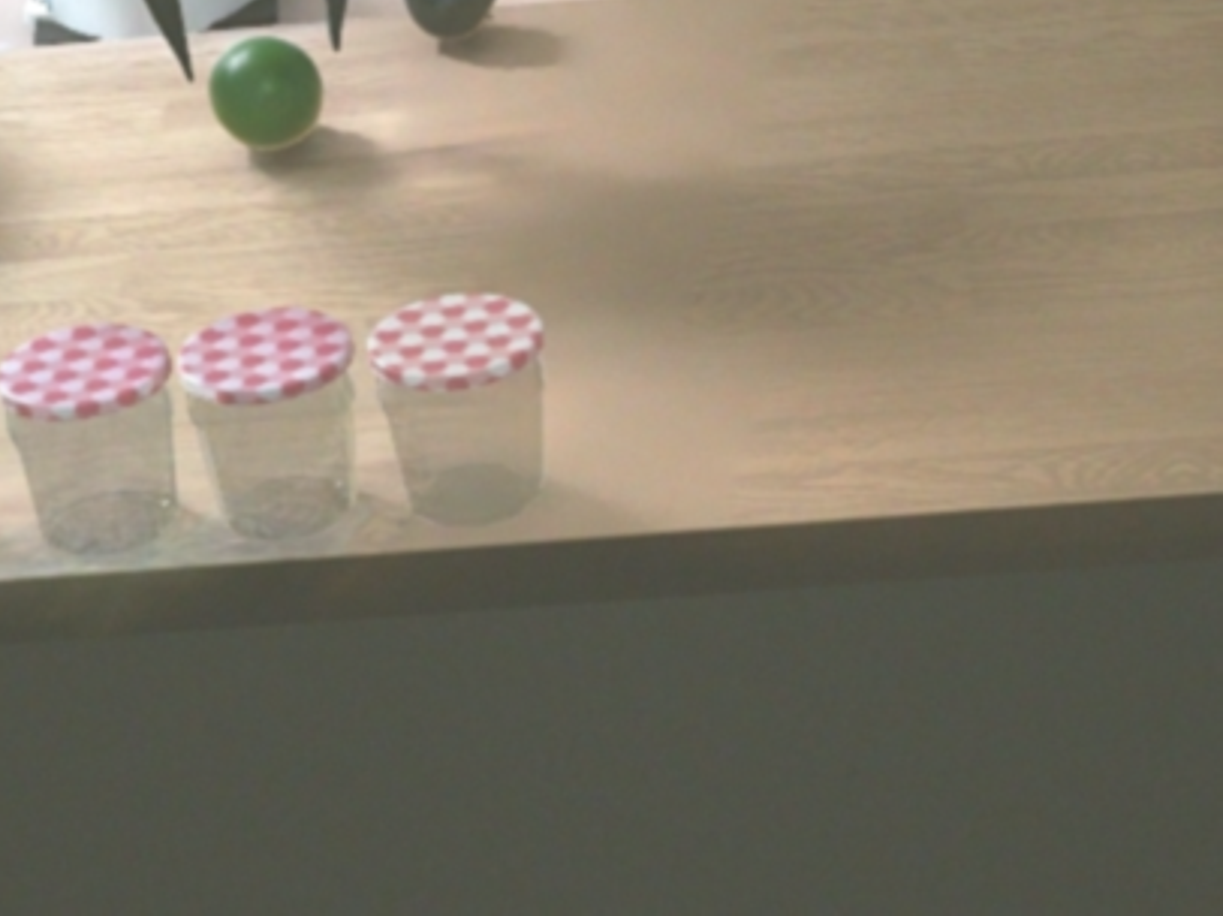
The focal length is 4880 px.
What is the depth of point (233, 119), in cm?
283.4
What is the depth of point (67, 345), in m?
2.476
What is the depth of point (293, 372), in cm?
242.2
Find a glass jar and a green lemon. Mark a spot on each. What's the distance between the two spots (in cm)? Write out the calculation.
Glass jar: pixel (492, 474), depth ≈ 243.3 cm
Green lemon: pixel (272, 85), depth ≈ 281.8 cm
Gap in the image plane ≈ 24.7 cm
Depth gap = 281.8 - 243.3 = 38.5 cm
Total distance = √(gap in the image plane² + depth gap²) = √(24.7² + 38.5²) = 45.7 cm
